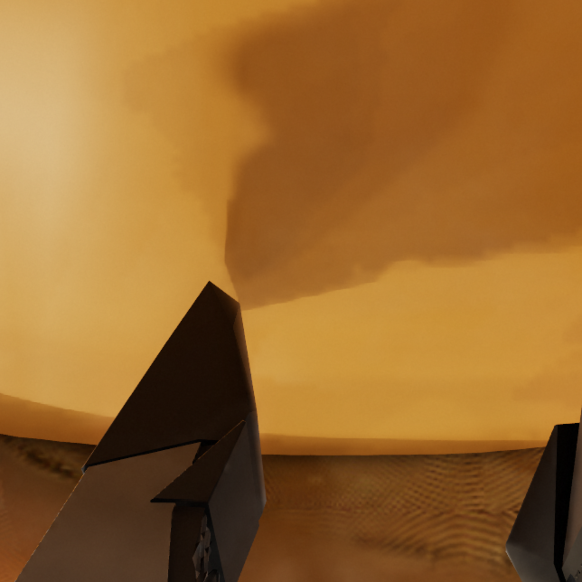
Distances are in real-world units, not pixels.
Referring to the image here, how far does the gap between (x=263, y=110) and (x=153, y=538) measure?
0.036 m

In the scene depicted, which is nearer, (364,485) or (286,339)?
(286,339)

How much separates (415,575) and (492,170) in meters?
0.133

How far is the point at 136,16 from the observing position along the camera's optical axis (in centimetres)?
5.2

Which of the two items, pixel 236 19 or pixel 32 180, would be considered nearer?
pixel 236 19

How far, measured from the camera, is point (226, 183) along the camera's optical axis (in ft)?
0.241

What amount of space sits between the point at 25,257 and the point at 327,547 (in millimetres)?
121

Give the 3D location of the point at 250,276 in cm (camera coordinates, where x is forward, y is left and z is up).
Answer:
(9.5, 0.5, 0.2)

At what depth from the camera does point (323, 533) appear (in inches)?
7.40

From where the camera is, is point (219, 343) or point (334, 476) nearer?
point (219, 343)

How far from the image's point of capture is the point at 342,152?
6.8 centimetres

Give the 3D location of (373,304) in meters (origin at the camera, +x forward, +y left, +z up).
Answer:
(0.103, -0.011, -0.002)

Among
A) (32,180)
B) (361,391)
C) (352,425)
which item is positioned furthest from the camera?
(352,425)

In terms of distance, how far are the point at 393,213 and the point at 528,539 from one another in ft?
0.162

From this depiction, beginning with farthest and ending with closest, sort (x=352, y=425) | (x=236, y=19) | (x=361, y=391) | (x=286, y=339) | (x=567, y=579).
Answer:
1. (x=352, y=425)
2. (x=361, y=391)
3. (x=286, y=339)
4. (x=567, y=579)
5. (x=236, y=19)

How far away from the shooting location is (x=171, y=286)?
0.099 metres

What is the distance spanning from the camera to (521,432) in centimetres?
17.6

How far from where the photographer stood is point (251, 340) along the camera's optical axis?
0.118 m

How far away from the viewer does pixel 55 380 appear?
0.143 metres

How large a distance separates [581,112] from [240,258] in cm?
4.3

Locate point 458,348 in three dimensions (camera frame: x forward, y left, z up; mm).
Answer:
(120, -26, -9)

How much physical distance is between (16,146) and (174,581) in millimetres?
39

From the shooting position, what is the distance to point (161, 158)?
0.070 meters
